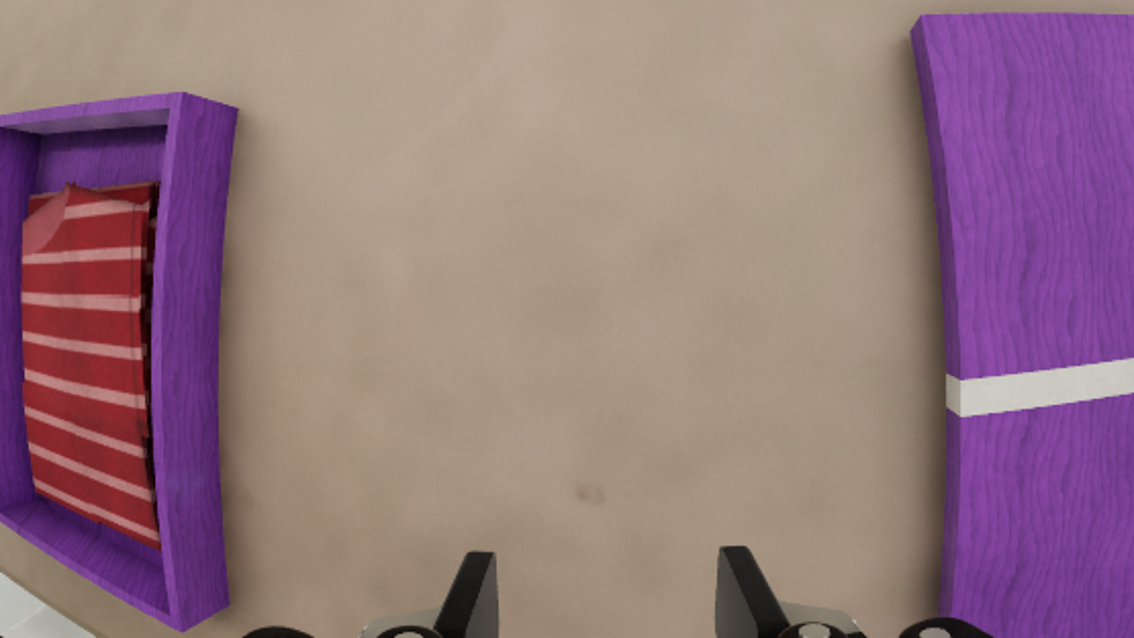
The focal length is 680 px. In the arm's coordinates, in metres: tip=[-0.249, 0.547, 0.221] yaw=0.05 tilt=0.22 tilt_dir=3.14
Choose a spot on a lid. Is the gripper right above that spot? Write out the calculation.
Lid: at (1124, 395)
Spot straight below the gripper: (674, 439)
Offset right in the image ≈ 0.188 m
Offset up in the image ≈ 0.021 m
Image right, in the arm's axes = (cos(yaw), sin(yaw)) = (cos(0.05), sin(0.05)) = (0.999, 0.050)
Image up, in the arm's axes = (-sin(yaw), cos(yaw)) = (-0.050, 0.999)
Move = offset right × image right + offset up × image up = 0.188 × (0.999, 0.050) + 0.021 × (-0.050, 0.999) = (0.187, 0.030) m
Goal = tip + move = (-0.249, 0.547) + (0.187, 0.030) = (-0.062, 0.577) m
Distance to move = √(0.187² + 0.030²) = 0.189 m
Lined up (within 0.02 m)? 0.189 ≥ 0.02, so no
